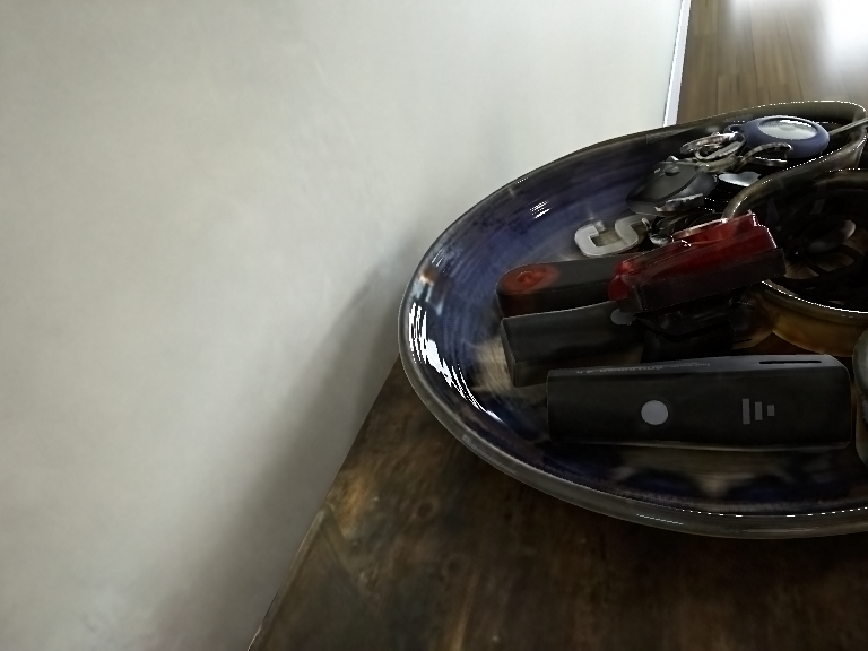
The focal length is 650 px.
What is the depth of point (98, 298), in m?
0.194
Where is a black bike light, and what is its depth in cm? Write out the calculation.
Pixel: (671, 392)
Endpoints: (699, 358), (699, 449)
Apparent size = 449 − 358 = 91 px
Real size ≈ 3.4 cm
Depth = focal length × real size / apparent size = 650 × 3.4 / 91 = 24.3 cm
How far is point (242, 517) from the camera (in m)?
0.250
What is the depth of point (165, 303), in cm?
21.7
